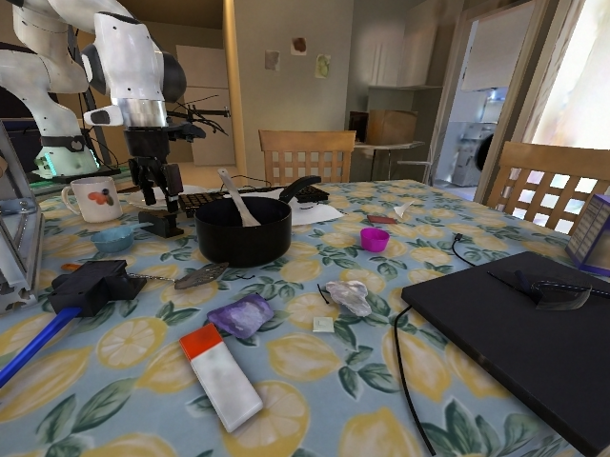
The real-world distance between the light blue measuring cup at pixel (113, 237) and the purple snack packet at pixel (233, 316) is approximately 37.4 centimetres.
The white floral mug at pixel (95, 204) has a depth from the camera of 60.7 centimetres.
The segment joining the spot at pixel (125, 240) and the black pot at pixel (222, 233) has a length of 23.0 centimetres.
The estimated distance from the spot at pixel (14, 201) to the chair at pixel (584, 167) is 150.6 centimetres.
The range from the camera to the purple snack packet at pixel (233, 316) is 33.2 centimetres.
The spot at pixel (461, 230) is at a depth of 63.0 centimetres.
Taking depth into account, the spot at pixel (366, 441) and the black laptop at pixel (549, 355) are 23.2 centimetres apart.
